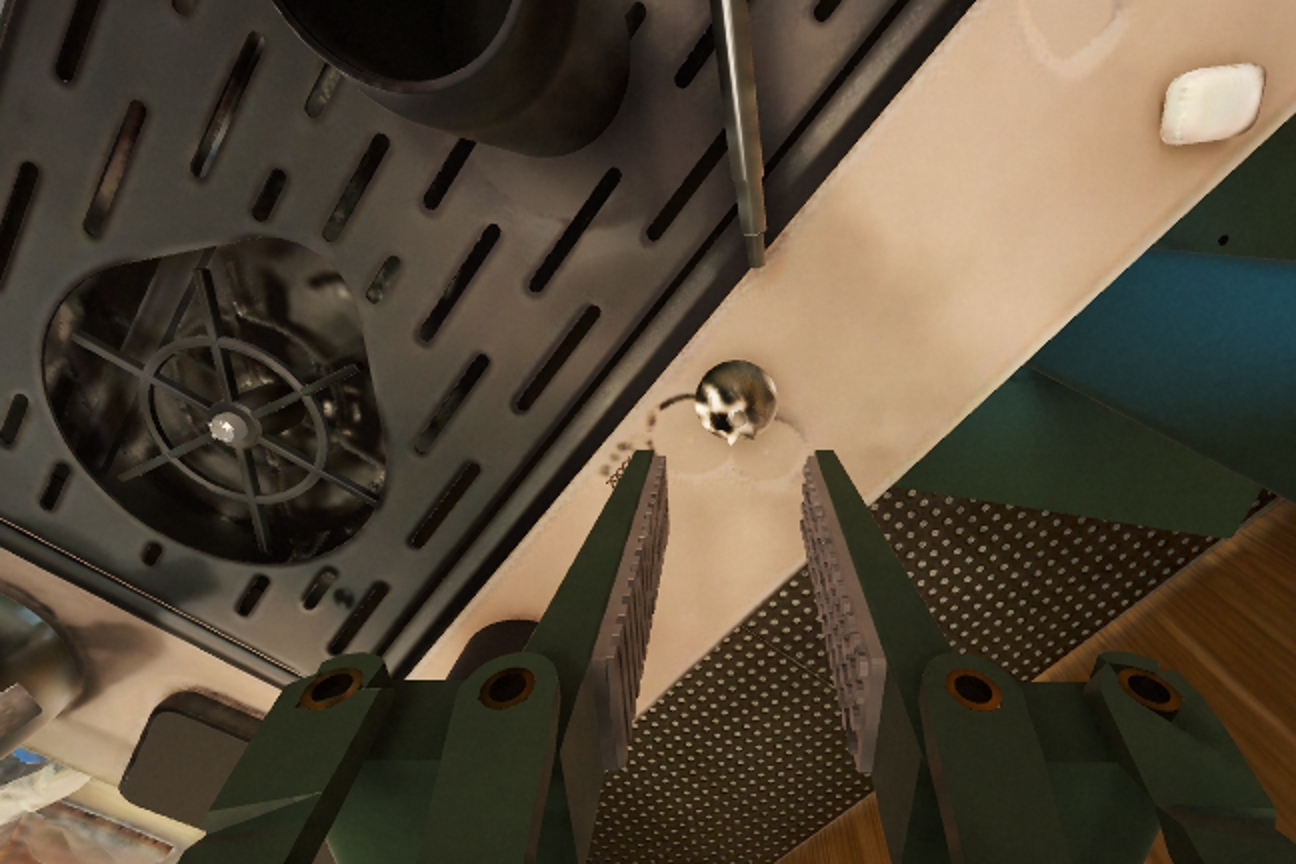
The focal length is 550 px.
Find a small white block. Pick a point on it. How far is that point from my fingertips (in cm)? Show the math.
Where the fingertips would meet: at (734, 497), depth ≈ 13.8 cm
Small white block: at (1205, 101), depth ≈ 14.0 cm
Forward = object depth - fingertip depth = 14.0 - 13.8 = 0.2 cm
Right of the fingertips ≈ 11.9 cm
Down from the fingertips ≈ -10.0 cm
Straight-line distance = √(forward² + right² + down²) = √(0.2² + 11.9² + (-10.0)²) = 15.5 cm
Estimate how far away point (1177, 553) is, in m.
1.17
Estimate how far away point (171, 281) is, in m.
0.19
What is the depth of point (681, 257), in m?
0.17
